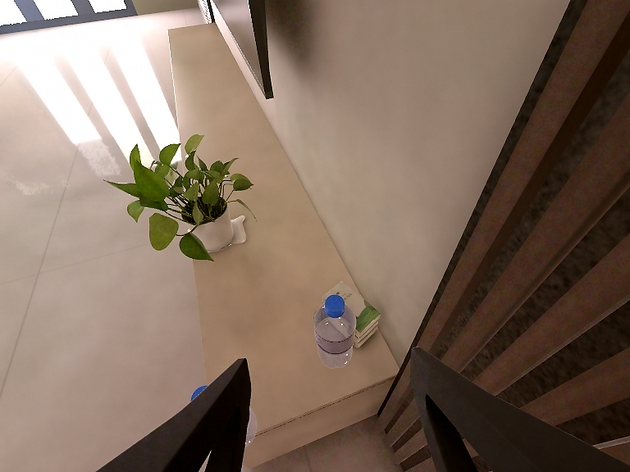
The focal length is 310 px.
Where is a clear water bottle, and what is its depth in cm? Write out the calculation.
Position in the image: (330, 351)
Endpoints: (315, 335), (355, 335)
Span in pixels = 355 - 315 = 40 px
Physical span ≈ 6.3 cm
Distance from the camera = focal length × physical span / span in pixels = 310 × 6.3 / 40 = 48.8 cm
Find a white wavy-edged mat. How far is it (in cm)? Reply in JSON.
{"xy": [236, 238], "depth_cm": 79.3}
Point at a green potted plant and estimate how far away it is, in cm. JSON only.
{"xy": [152, 190], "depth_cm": 59.0}
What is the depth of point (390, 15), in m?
0.298
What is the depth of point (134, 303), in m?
1.013
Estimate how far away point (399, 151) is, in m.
0.351
